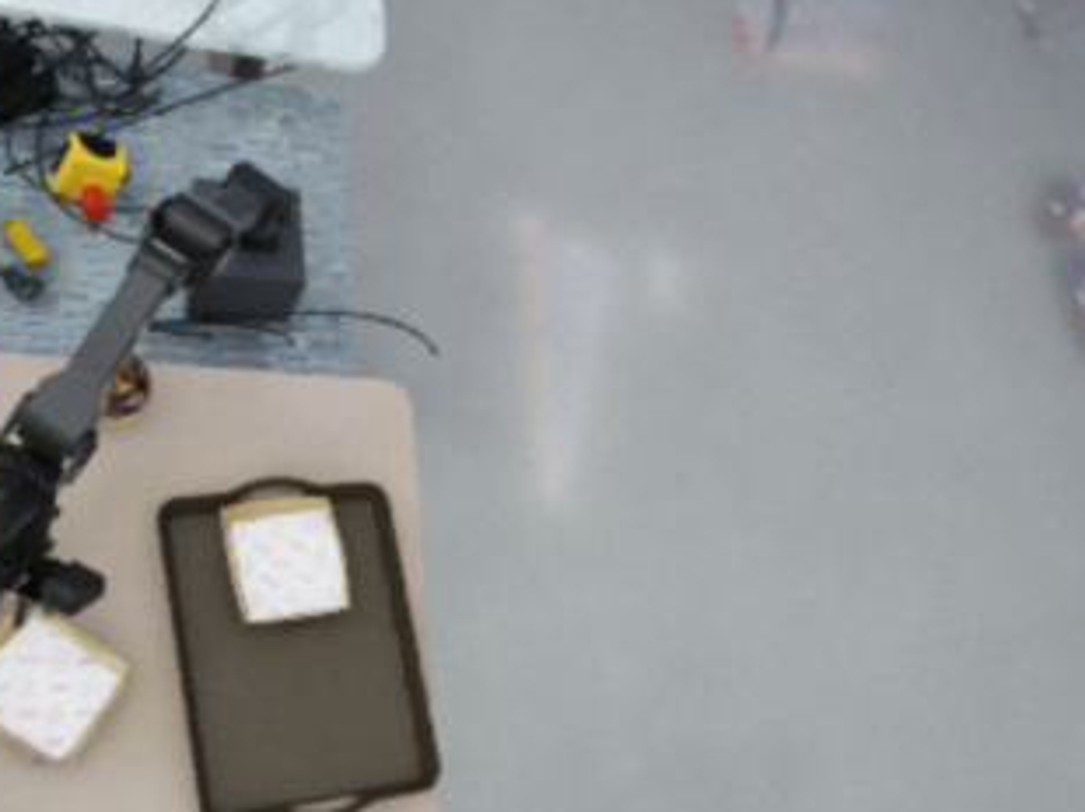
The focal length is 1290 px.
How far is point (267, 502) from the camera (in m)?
1.551
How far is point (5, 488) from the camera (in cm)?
120.2
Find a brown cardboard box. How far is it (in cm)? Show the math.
Location: (113, 666)
Opposite edges: (5, 737), (76, 630)
Apparent size = sqrt((76 - 5)^2 + (737 - 630)^2) = 128 px
Real size: about 13.8 cm
Distance = focal length * real size / apparent size = 1290 * 13.8 / 128 = 139.1 cm
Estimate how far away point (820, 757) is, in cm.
282.8
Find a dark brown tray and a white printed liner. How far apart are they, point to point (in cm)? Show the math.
Dark brown tray: pixel (365, 733), depth: about 154.6 cm
White printed liner: pixel (40, 666), depth: about 143.3 cm
Difference across the image: about 36.2 cm
Depth difference = 154.6 - 143.3 = 11.3 cm
Distance = sqrt(difference across the image^2 + depth difference^2) = sqrt(36.2^2 + 11.3^2) = 37.9 cm
